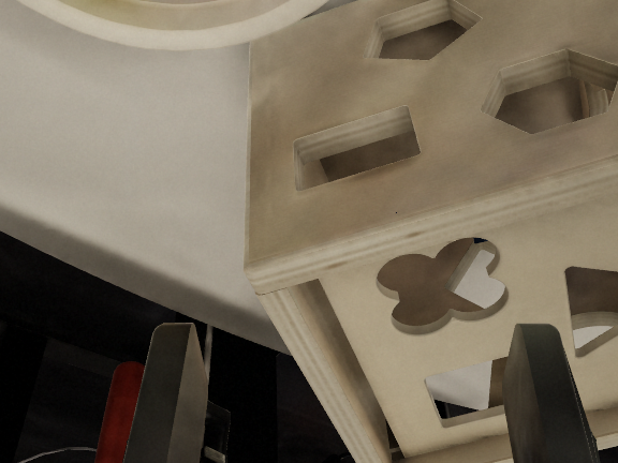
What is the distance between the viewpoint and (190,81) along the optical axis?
32.6 centimetres

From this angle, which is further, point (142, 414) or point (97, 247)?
point (97, 247)

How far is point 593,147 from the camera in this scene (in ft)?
0.634

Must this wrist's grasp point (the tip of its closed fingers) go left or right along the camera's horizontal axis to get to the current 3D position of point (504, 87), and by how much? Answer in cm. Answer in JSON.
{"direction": "right", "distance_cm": 5.5}

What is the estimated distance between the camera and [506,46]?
242 millimetres

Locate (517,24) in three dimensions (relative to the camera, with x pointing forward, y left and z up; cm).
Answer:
(24.9, -7.2, 7.1)

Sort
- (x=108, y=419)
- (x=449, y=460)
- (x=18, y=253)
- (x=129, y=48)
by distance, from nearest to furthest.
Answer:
(x=449, y=460) → (x=129, y=48) → (x=108, y=419) → (x=18, y=253)

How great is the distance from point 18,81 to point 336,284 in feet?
0.602

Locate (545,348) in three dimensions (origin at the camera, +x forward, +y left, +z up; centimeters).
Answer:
(11.5, -3.8, -1.9)

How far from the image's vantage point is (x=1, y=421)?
1289 mm

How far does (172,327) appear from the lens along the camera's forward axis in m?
0.121

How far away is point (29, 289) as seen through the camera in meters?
1.453

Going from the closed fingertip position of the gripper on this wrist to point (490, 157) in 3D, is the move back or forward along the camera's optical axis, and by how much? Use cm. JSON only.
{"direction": "forward", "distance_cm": 7.3}

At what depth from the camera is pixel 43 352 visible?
142.8 cm

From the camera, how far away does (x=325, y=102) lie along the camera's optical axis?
25.4 cm

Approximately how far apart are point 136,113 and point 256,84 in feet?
0.262

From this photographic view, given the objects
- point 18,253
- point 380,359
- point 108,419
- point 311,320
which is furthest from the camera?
point 18,253

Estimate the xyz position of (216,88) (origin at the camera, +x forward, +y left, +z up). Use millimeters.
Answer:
(329, 41, 64)

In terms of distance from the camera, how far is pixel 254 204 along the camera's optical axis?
22.6 centimetres

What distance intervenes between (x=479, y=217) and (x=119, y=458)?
0.305 metres

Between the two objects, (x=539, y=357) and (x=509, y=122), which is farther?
(x=509, y=122)

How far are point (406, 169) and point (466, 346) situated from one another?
0.239 feet

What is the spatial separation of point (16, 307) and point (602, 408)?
139.0 cm

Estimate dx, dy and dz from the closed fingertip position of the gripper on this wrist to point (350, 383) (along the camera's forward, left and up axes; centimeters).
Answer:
(12.7, -0.6, -3.3)

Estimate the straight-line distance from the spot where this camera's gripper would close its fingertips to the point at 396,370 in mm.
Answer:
129

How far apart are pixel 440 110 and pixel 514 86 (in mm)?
29

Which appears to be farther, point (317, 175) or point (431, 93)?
point (317, 175)
